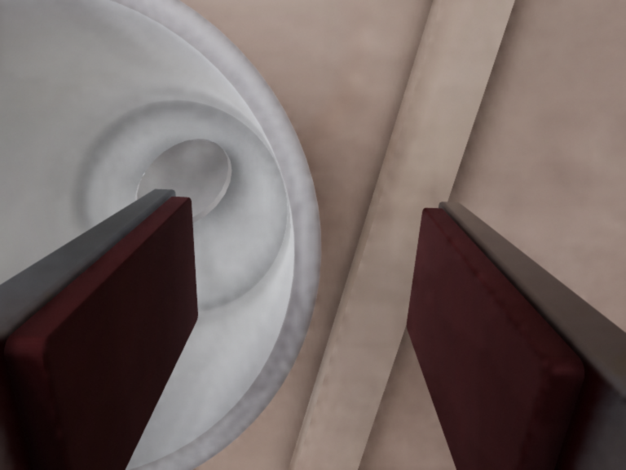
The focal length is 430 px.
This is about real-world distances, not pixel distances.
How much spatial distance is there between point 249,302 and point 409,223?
0.058 metres

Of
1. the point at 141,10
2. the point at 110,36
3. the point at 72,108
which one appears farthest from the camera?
the point at 72,108

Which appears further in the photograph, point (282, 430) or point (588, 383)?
point (282, 430)

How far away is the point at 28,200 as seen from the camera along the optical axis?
0.124 metres

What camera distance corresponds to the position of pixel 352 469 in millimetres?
154

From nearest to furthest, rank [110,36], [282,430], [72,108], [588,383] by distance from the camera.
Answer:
[588,383]
[110,36]
[72,108]
[282,430]

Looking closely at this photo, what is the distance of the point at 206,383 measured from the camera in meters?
0.094

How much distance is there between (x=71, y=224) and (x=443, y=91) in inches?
5.04

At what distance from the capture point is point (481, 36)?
13.2 cm

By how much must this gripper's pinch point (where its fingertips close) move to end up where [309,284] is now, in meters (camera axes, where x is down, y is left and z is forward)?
(0.003, -0.001, -0.008)

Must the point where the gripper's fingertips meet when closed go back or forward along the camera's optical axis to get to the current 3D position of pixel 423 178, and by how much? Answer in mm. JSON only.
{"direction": "forward", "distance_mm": 63}

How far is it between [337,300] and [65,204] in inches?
3.89

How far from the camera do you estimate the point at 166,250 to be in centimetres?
6.0

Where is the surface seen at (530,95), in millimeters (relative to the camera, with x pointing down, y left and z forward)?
(-49, -76, 151)

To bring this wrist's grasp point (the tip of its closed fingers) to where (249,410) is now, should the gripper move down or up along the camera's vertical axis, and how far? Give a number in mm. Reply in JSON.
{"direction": "down", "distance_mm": 24}

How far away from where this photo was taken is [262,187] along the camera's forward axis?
148 millimetres

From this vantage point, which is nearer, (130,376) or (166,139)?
(130,376)

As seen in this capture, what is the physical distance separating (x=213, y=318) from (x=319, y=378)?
4.6 cm

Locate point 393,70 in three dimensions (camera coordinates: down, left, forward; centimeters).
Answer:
(-5.7, -2.8, 14.9)

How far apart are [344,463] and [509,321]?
136 mm

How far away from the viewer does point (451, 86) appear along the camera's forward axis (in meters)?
0.134

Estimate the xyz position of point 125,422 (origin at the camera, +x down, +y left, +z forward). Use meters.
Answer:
(0.021, 0.021, 0.048)

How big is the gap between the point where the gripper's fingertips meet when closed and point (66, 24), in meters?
0.061

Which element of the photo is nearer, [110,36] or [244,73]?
[244,73]

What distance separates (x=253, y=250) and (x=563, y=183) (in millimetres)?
114

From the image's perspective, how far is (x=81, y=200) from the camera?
0.481 feet

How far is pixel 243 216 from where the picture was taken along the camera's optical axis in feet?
0.492
